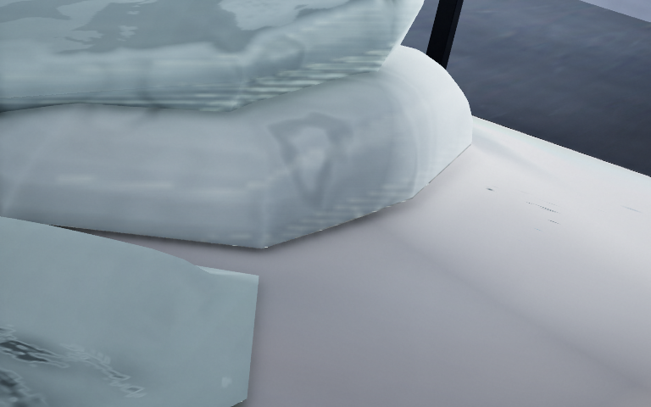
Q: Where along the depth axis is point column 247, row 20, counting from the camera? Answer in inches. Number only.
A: 44.3
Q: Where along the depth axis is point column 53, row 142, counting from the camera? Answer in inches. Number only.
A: 40.6
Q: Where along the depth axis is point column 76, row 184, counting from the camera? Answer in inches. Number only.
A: 40.1
